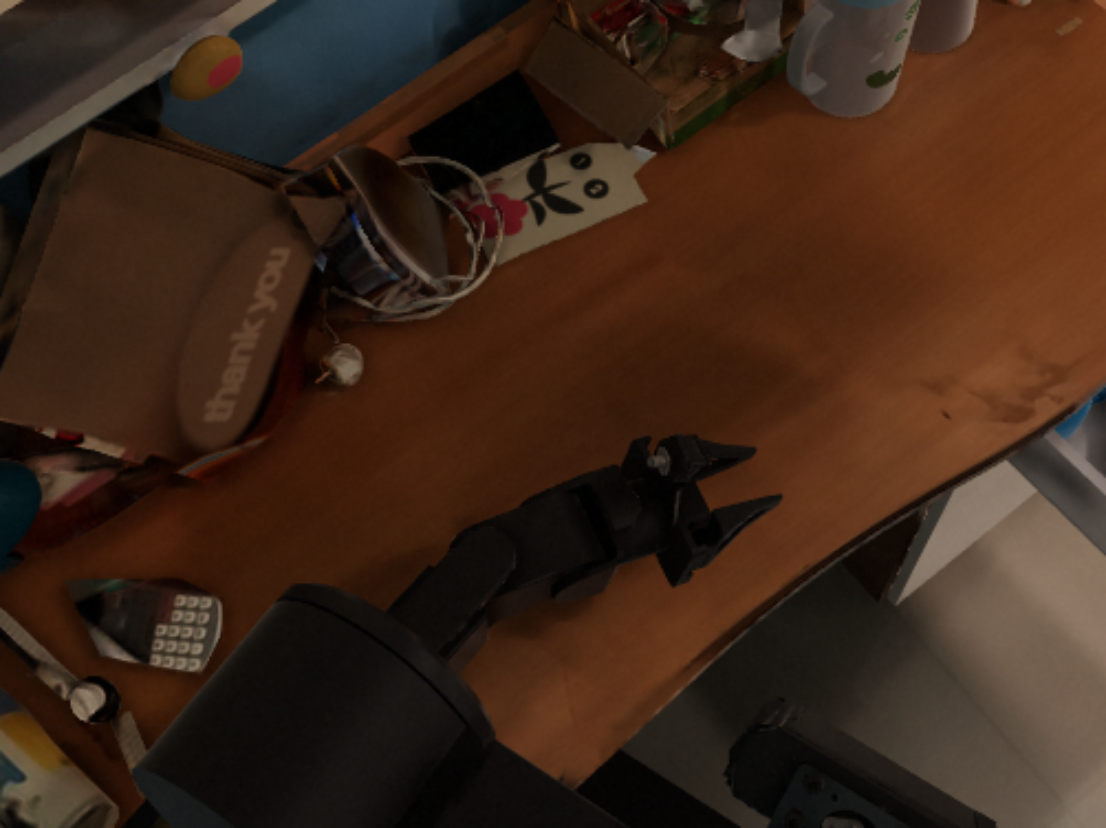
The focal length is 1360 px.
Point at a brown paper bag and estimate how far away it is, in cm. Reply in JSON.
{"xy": [124, 311], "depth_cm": 116.1}
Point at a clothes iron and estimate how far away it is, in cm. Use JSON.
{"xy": [360, 201], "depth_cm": 114.7}
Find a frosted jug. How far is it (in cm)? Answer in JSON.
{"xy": [842, 80], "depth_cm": 130.4}
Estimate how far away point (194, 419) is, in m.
1.221
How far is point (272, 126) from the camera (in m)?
1.341
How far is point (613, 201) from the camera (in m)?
1.350
